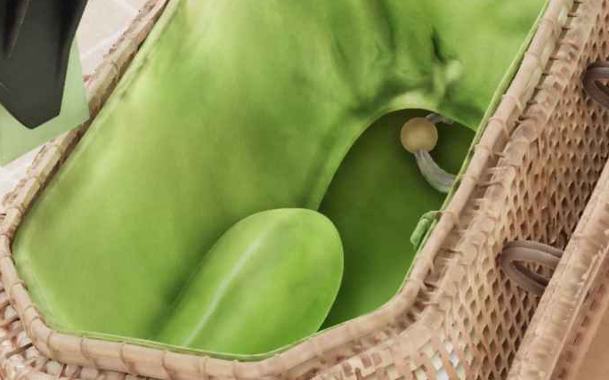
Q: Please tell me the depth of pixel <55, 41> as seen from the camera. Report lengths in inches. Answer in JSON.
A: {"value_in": 31}
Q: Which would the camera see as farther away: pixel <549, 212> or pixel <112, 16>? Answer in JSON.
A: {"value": "pixel <112, 16>"}
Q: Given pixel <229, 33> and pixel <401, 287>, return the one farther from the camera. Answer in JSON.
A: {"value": "pixel <229, 33>"}
